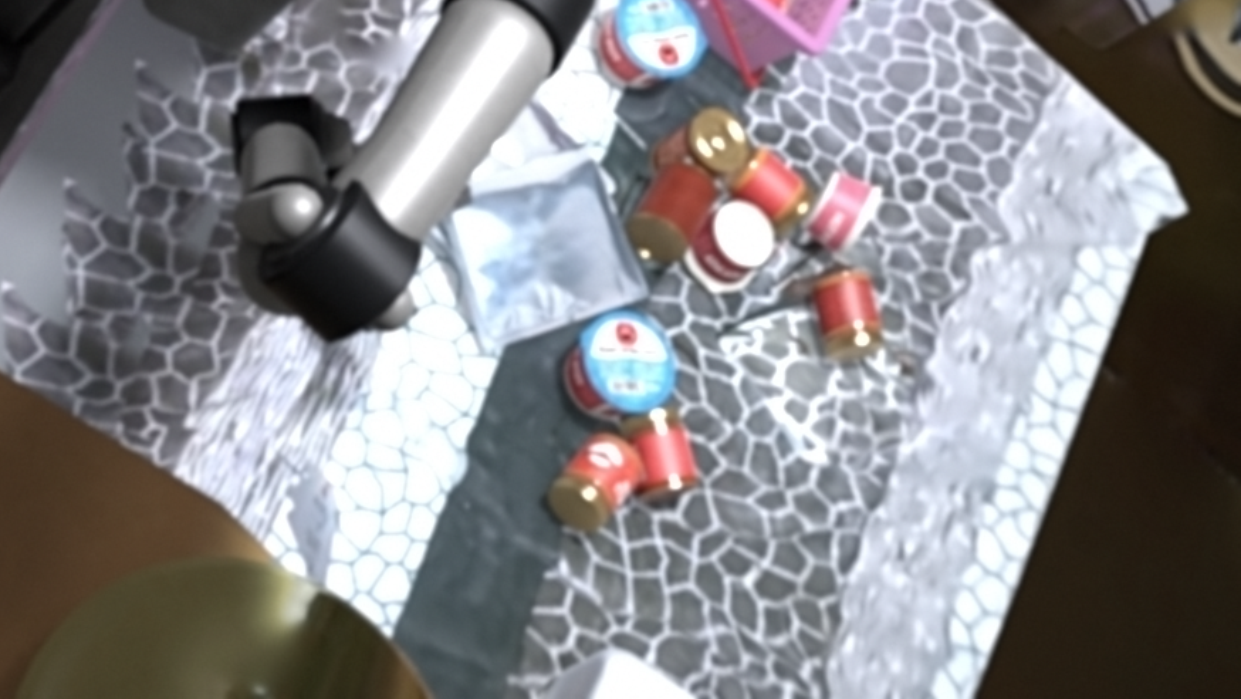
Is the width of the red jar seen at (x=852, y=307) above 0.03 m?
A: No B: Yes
B: Yes
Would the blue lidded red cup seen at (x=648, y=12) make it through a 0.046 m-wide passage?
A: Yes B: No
B: No
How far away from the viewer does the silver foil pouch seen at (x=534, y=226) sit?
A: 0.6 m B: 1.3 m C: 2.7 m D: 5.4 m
C: 2.7 m
